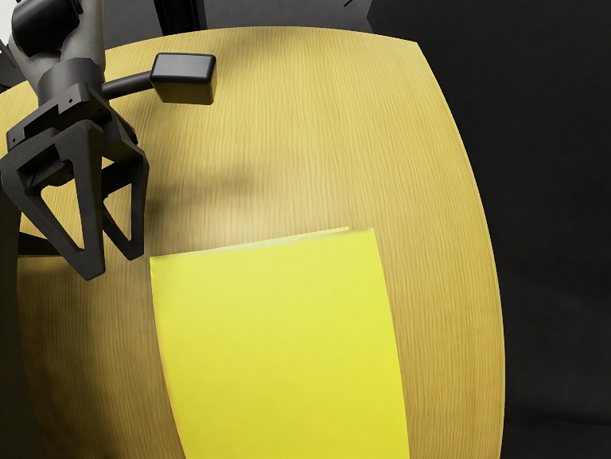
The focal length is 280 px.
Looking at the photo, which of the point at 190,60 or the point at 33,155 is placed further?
the point at 190,60

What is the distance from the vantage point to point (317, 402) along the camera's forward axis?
16.9cm

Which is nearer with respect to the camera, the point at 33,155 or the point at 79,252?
the point at 33,155

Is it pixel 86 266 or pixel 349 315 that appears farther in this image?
pixel 349 315

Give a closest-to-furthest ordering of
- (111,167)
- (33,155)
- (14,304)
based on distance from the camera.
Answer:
(33,155), (14,304), (111,167)

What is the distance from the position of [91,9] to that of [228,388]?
0.286m

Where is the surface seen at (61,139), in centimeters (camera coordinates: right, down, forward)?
(-11.7, -4.3, 9.1)

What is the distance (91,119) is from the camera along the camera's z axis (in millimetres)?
130

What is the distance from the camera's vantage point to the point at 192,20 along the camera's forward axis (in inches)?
19.05

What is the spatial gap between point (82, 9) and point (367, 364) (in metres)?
0.328

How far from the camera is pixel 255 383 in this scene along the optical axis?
16.8 cm

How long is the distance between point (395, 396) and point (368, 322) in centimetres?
6.5

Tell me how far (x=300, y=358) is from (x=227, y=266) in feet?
0.268

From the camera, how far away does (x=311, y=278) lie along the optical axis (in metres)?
0.193

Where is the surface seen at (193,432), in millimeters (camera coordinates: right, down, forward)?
(-81, 146, 150)

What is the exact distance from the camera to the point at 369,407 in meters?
0.172

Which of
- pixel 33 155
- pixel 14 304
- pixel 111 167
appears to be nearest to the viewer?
pixel 33 155

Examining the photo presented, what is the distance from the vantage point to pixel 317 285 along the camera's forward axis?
0.193 m

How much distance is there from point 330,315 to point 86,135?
7.28 inches

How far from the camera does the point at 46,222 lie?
0.100 m

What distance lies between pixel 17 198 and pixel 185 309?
0.435 ft

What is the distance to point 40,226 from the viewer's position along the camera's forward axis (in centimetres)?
9.9

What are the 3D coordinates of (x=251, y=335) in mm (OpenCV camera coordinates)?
(-37, 73, 177)
